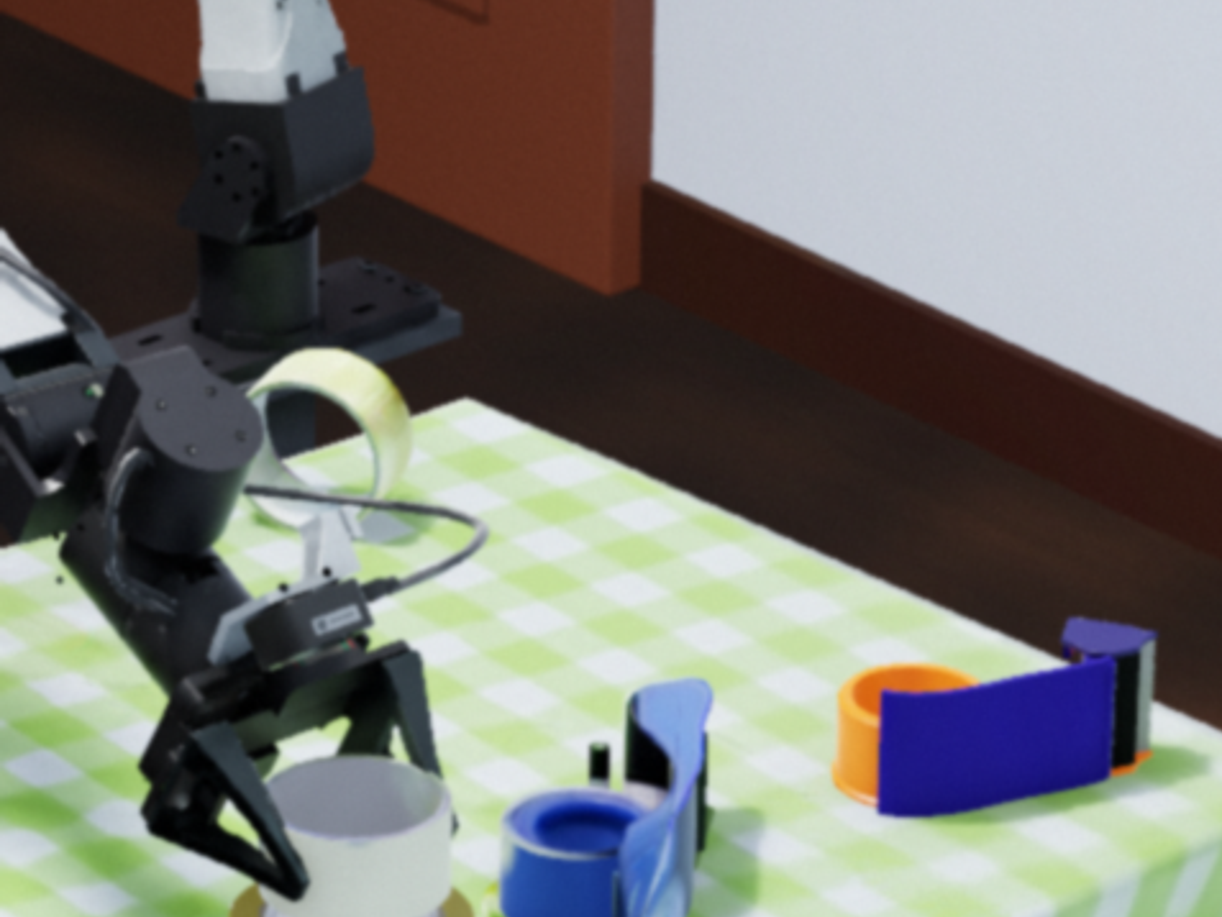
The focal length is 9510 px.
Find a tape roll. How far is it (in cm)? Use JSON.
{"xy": [375, 810], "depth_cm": 419.5}
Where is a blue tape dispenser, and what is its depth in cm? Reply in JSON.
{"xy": [585, 872], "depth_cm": 433.3}
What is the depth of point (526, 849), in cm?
433.6
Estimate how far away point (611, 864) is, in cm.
433.6
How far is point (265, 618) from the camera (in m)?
4.10
